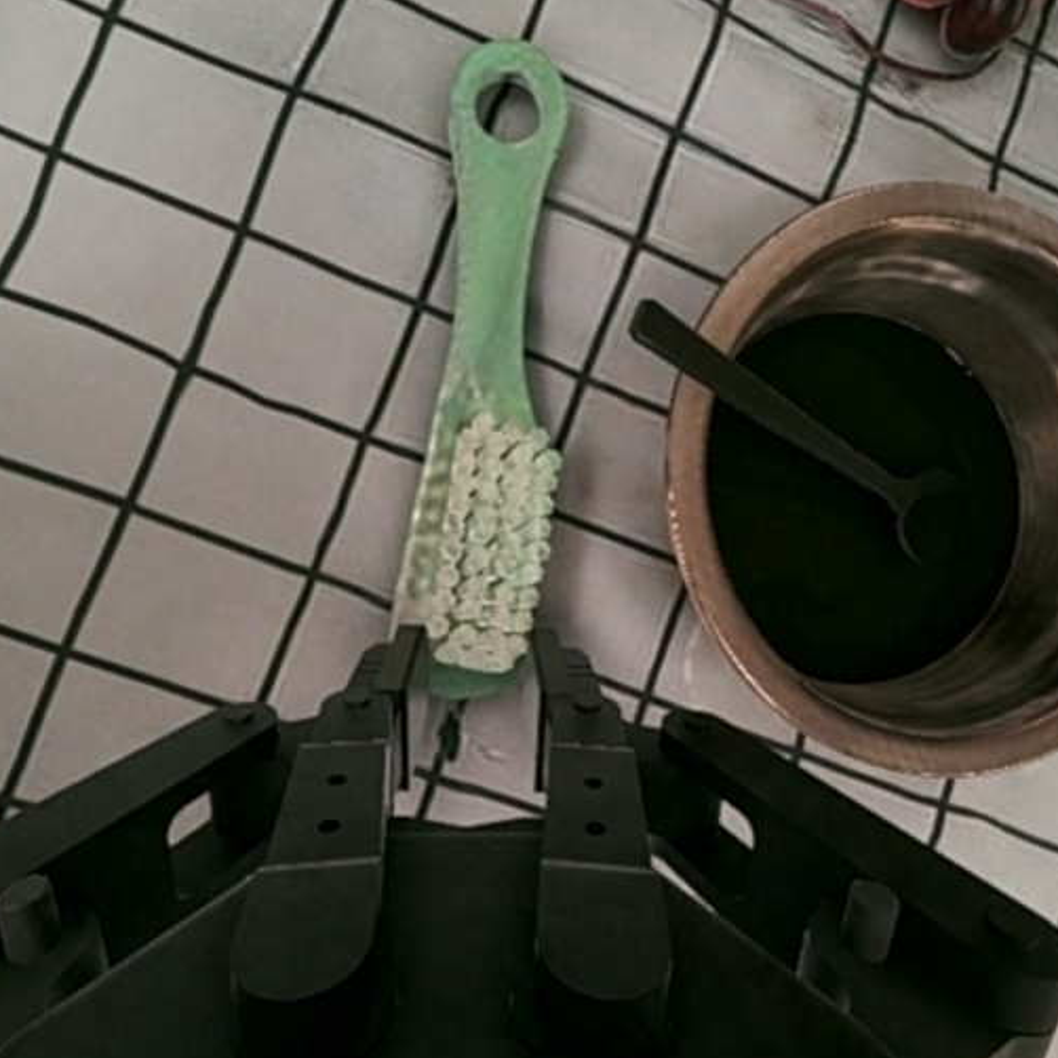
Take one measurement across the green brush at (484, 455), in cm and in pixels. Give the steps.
Actual size ≈ 16.6 cm
Edge pixels: (457, 699), (531, 44)
Size in pixels = √((531 − 457)² + (699 − 44)²) = 659 px
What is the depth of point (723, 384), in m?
0.134
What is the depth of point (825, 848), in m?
0.082
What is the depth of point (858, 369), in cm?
17.9
